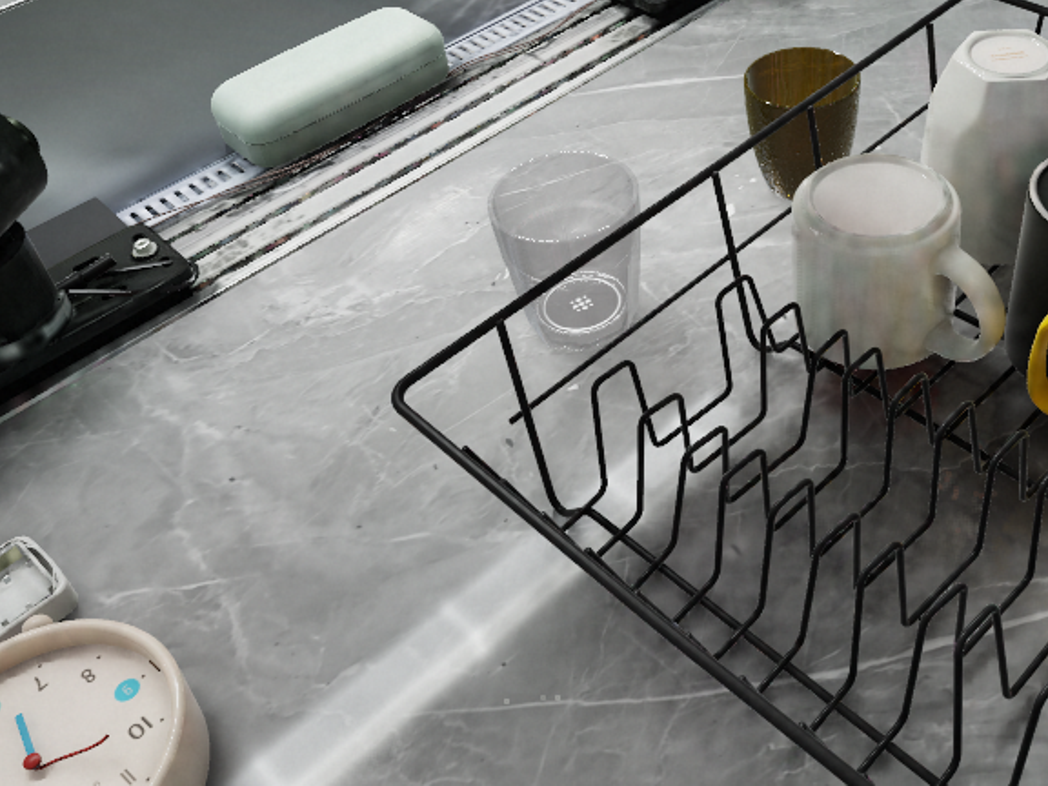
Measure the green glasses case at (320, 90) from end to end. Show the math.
Physical span ~ 17.4 cm
Edges: (222, 138), (440, 33)
Span in the image = sqrt((440 - 222)**2 + (138 - 33)**2) = 242 px
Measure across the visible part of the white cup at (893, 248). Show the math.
Physical span ~ 11.1 cm
Edges: (885, 153), (905, 365)
Span in the image = sqrt((905 - 885)**2 + (365 - 153)**2) = 213 px
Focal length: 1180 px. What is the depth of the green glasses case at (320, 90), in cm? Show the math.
Distance = focal length * physical span / span in the image = 1180 * 17.4 / 242 = 84.8 cm
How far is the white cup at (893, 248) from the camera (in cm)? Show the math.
Distance = focal length * physical span / span in the image = 1180 * 11.1 / 213 = 61.5 cm
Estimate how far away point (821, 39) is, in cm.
92.6
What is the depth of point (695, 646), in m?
0.40
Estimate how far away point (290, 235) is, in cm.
78.9
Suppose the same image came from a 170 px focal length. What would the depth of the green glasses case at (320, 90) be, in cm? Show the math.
Distance = focal length * physical span / span in the image = 170 * 17.4 / 242 = 12.2 cm
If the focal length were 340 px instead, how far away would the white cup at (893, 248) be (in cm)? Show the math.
Distance = focal length * physical span / span in the image = 340 * 11.1 / 213 = 17.7 cm
